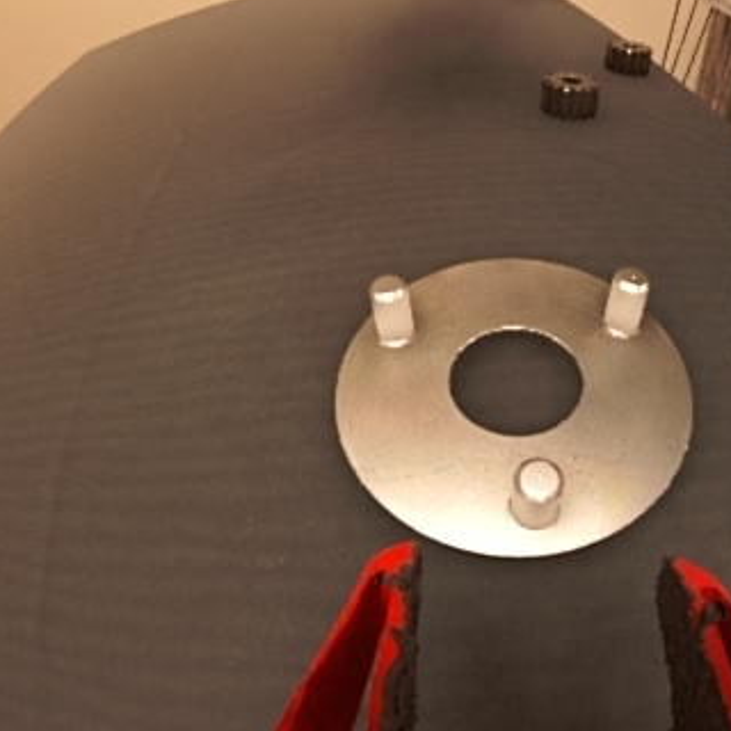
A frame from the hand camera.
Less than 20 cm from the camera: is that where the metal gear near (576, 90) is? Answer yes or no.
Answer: No.
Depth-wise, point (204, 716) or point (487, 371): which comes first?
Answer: Point (204, 716).
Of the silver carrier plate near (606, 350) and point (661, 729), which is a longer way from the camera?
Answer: The silver carrier plate near (606, 350).
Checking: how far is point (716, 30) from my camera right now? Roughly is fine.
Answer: 78 cm.
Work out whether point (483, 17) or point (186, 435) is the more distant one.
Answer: Point (483, 17).
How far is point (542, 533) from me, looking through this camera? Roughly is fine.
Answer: 15 cm.
